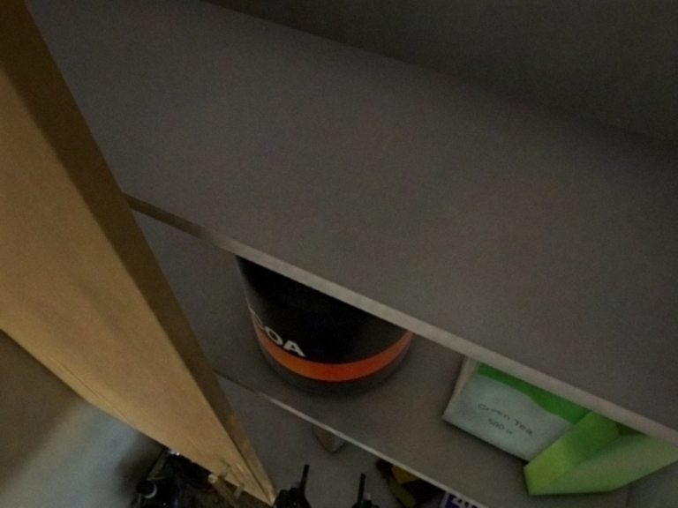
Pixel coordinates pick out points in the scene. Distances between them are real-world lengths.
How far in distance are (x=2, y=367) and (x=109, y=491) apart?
58.4 cm

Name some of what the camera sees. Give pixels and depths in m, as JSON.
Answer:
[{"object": "cabinet door", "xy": [101, 312], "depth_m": 0.373}]

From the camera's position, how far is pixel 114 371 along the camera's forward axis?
0.555 meters

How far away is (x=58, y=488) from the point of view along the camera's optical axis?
1014 mm

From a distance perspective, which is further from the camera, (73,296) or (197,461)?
(197,461)

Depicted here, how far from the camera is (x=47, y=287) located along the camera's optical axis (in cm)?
39.0

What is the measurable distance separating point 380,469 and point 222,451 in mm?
315

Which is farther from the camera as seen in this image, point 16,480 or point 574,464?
point 16,480

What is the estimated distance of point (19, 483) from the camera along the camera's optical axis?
0.902 metres

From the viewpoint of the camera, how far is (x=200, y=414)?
1.663 feet

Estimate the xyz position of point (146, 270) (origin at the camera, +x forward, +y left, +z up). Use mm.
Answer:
(287, 106, -9)

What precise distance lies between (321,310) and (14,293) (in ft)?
0.920

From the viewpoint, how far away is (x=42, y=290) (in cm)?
40.7

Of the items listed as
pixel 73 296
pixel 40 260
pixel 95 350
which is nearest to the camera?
pixel 40 260

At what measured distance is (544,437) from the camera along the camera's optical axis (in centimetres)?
50.5

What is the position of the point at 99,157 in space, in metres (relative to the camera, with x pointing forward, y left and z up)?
(0.224, 0.102, 0.041)

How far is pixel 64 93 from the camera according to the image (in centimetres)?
19.6

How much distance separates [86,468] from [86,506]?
12.4cm
